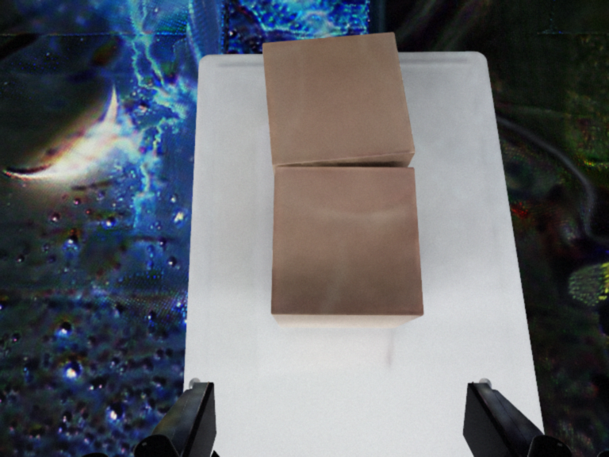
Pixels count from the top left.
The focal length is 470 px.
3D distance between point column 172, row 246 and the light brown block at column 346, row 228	30 centimetres
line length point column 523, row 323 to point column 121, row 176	39 centimetres
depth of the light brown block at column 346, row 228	18 centimetres
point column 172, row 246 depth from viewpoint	44 centimetres
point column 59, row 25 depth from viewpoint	52 centimetres
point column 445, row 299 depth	23 centimetres
